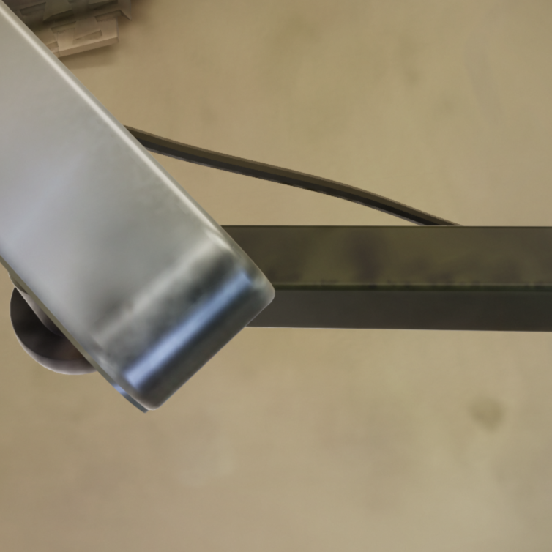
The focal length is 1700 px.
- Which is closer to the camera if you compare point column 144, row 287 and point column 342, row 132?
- point column 144, row 287
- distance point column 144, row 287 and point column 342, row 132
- 177 centimetres
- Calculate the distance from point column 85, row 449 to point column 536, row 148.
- 64 centimetres
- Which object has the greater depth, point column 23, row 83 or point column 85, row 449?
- point column 85, row 449
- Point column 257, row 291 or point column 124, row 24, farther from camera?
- point column 124, row 24
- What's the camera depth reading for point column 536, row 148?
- 202 centimetres
